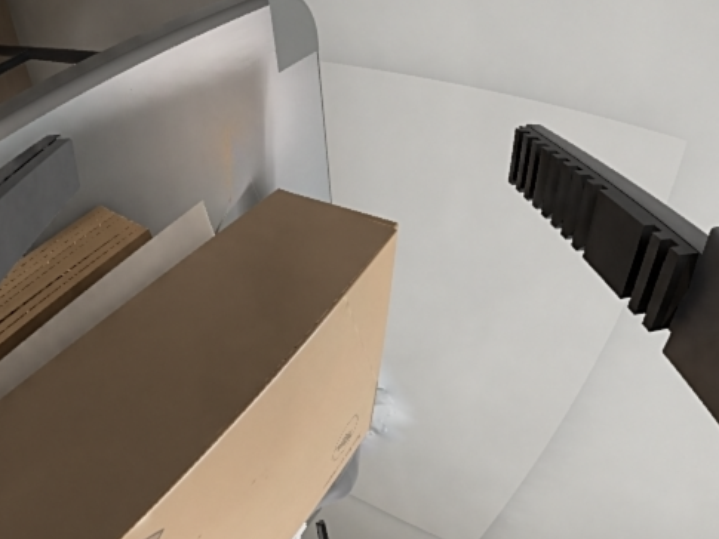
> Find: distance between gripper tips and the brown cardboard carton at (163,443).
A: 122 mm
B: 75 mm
A: 122 mm
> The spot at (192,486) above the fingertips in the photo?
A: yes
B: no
B: no
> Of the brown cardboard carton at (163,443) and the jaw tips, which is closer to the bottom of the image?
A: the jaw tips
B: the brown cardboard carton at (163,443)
B: the brown cardboard carton at (163,443)
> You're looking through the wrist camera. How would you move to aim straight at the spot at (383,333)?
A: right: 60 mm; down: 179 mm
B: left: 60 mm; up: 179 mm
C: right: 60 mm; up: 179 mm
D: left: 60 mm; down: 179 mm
A: right: 60 mm; down: 179 mm
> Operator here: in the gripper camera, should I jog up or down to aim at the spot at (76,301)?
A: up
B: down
B: down
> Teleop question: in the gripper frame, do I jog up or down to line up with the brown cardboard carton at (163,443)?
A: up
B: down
B: down
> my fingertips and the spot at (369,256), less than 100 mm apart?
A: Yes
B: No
B: No
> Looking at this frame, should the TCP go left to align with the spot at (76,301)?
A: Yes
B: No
A: Yes
